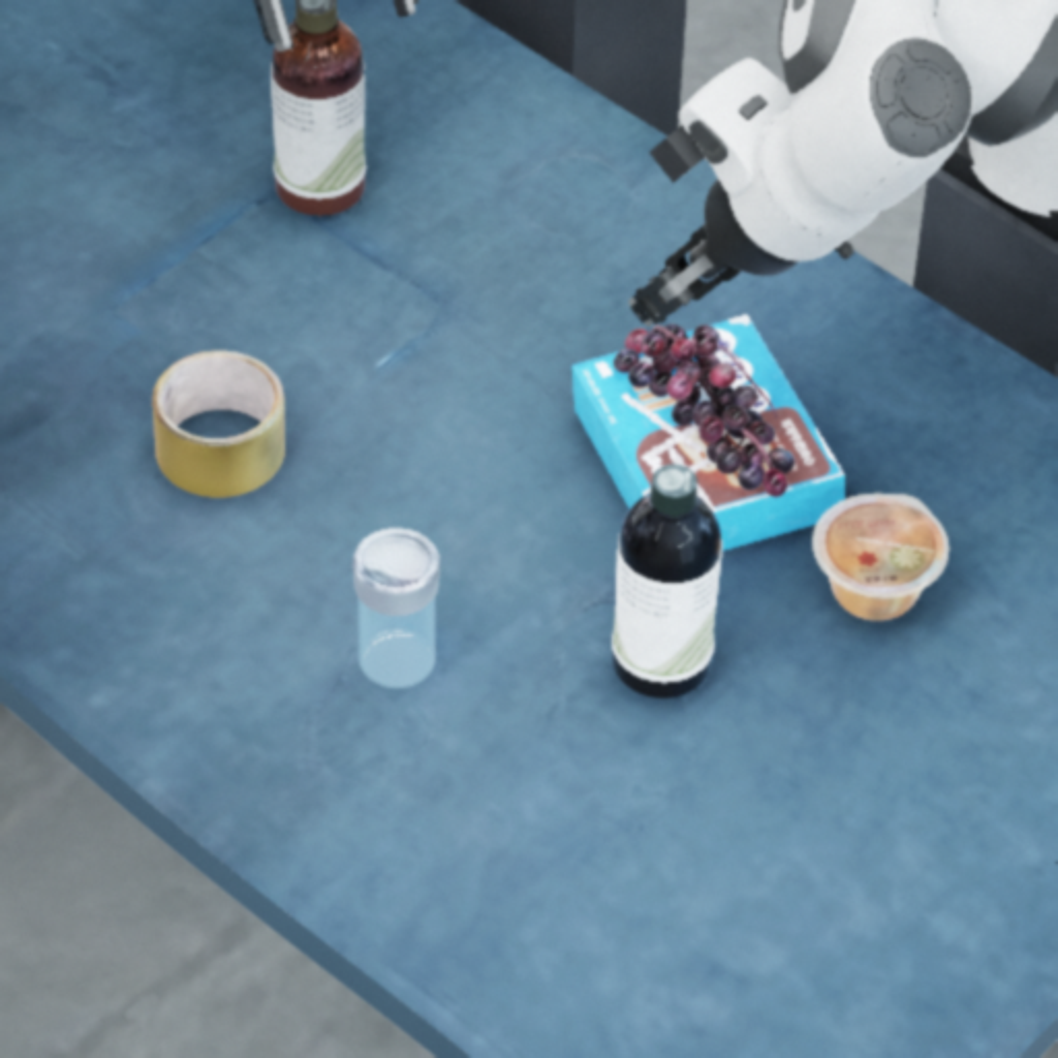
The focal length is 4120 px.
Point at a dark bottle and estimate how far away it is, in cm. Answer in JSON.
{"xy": [662, 546], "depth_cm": 264.2}
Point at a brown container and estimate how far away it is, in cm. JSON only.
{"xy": [335, 184], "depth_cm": 302.0}
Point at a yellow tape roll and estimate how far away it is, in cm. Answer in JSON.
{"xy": [251, 377], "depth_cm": 288.0}
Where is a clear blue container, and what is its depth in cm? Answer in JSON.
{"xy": [391, 664], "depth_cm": 272.8}
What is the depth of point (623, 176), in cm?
308.0
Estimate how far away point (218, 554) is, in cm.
282.5
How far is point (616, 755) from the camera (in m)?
2.718
